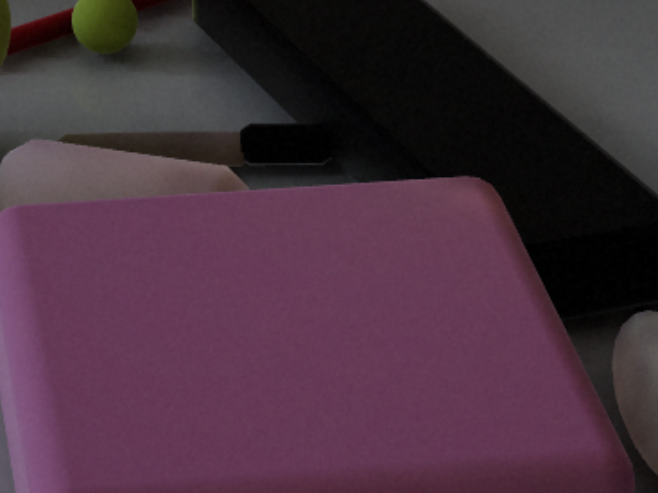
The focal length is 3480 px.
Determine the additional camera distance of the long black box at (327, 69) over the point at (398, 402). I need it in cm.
15.7 cm
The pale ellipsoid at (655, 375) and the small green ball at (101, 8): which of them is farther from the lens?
The small green ball
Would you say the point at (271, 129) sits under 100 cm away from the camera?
Yes
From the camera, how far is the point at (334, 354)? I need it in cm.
54.4 cm
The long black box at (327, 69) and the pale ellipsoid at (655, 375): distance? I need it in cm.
13.9 cm
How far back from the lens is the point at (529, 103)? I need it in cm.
67.1 cm
